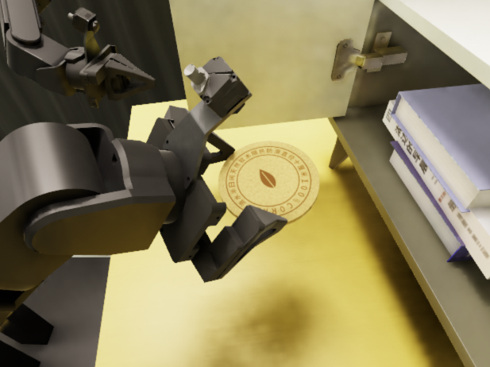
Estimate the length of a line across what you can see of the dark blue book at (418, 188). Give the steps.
Actual span: about 16.6 cm
Edge pixels: (391, 141), (460, 260)
Span in the image = sqrt((460 - 391)^2 + (260 - 141)^2) = 138 px
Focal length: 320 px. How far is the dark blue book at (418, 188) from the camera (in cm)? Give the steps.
Distance from the camera = focal length * actual span / span in the image = 320 * 16.6 / 138 = 38.5 cm
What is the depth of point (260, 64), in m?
0.453
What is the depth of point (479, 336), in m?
0.300
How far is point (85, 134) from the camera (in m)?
0.221
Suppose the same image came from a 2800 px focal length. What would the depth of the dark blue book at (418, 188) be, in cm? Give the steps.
Distance from the camera = focal length * actual span / span in the image = 2800 * 16.6 / 138 = 336.8 cm
